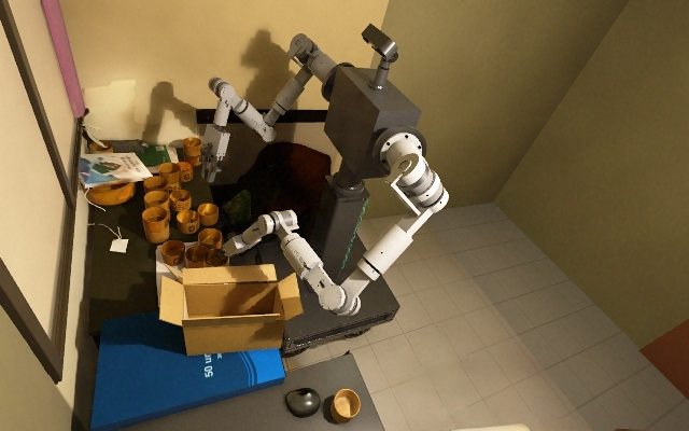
How much distance separates the camera from the black mouse?
1.052 metres
What distance is the brown cardboard box at (230, 304) from the camera at?
1.148 metres
The black mouse at (297, 401) is how far from the white book at (129, 169)?
1.158 metres
Give me the width of the black mouse, please.
0.102 metres
Which object lies further away from the lens, the blue box at (134, 359) or the white book at (129, 169)?
the white book
How much is the distance from the blue box at (134, 359) to the brown cardboard box at (230, 304)?
0.296 metres
